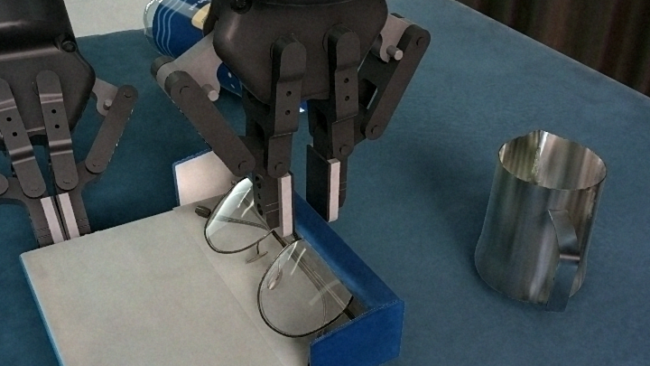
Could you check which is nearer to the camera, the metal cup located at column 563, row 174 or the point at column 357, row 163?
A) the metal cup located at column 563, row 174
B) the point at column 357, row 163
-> A
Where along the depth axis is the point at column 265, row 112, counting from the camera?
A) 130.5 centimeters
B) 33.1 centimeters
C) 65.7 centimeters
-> B
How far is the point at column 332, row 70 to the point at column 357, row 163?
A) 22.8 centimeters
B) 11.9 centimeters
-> A
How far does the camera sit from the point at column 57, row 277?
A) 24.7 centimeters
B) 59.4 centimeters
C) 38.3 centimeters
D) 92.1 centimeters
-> C
